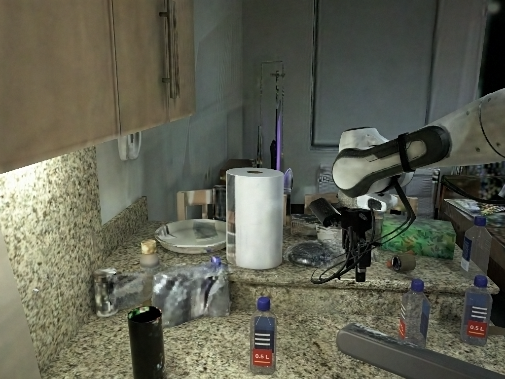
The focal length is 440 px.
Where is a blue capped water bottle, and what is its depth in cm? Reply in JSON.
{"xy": [474, 242], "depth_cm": 123.6}
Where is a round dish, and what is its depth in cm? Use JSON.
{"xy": [201, 239], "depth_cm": 156.3}
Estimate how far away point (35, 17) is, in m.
0.470
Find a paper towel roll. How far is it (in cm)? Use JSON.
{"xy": [245, 227], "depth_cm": 130.7}
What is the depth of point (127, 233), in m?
1.581
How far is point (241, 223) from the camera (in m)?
1.309
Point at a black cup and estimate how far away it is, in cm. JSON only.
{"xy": [148, 319], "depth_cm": 102.4}
